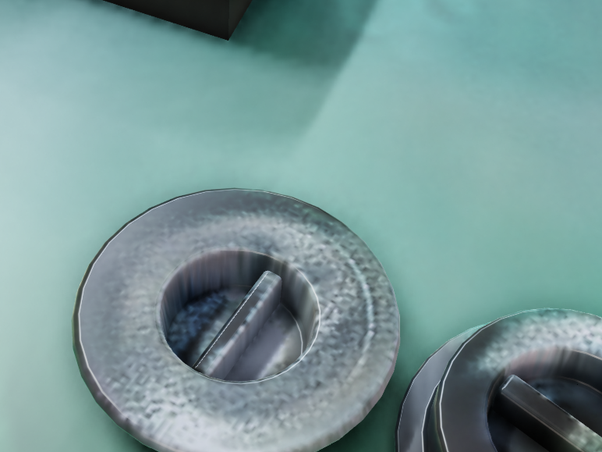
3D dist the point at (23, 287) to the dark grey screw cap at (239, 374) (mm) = 48
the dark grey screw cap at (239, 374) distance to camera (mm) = 224
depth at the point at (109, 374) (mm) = 210
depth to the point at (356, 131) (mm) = 269
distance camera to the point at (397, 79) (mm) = 280
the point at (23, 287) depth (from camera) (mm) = 239
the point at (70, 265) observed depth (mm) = 243
